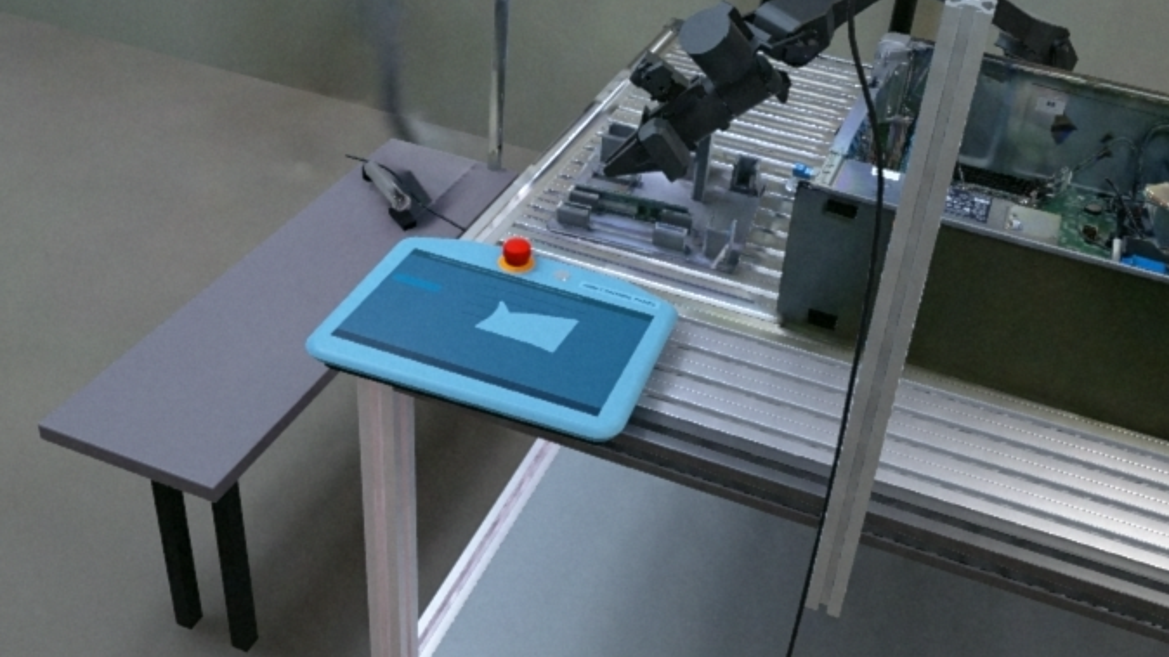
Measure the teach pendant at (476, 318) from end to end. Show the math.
Actual span ~ 29.8 cm
Opposite edges: (359, 284), (651, 369)
Span in the image = sqrt((651 - 359)**2 + (369 - 284)**2) = 304 px
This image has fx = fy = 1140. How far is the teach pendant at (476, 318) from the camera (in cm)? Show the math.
Distance = focal length * actual span / span in the image = 1140 * 29.8 / 304 = 111.8 cm
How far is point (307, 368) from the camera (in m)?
1.474
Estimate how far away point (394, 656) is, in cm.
127.2
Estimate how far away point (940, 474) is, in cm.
99.4
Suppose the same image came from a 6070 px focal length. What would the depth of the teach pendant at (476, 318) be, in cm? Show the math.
Distance = focal length * actual span / span in the image = 6070 * 29.8 / 304 = 595.0 cm
